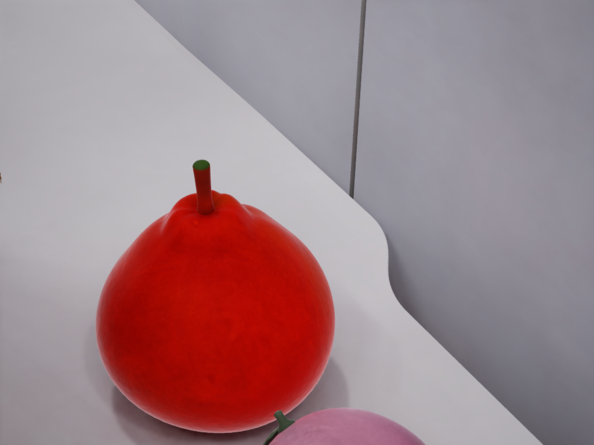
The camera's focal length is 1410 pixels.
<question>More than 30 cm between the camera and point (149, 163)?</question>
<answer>yes</answer>
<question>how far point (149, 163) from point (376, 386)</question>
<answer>approx. 18.8 cm</answer>
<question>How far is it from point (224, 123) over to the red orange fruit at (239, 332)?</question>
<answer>approx. 24.4 cm</answer>
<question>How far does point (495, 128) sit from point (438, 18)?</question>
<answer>approx. 5.0 cm</answer>
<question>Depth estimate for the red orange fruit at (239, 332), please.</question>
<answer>approx. 47.1 cm</answer>
